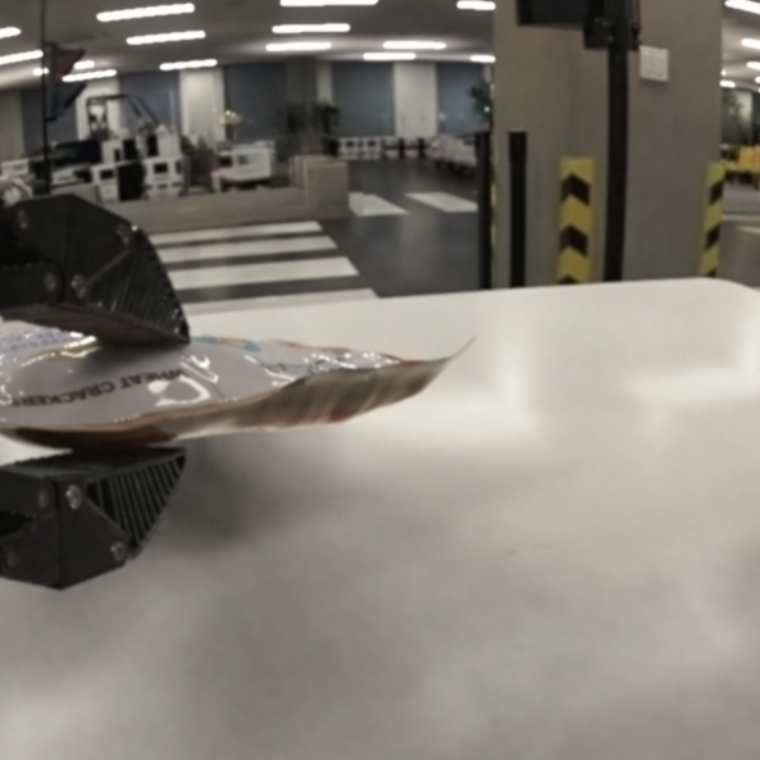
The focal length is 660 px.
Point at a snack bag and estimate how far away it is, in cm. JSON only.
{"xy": [48, 388], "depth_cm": 15.6}
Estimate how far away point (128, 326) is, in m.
0.159
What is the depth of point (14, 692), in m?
0.175
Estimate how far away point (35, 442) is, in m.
0.147
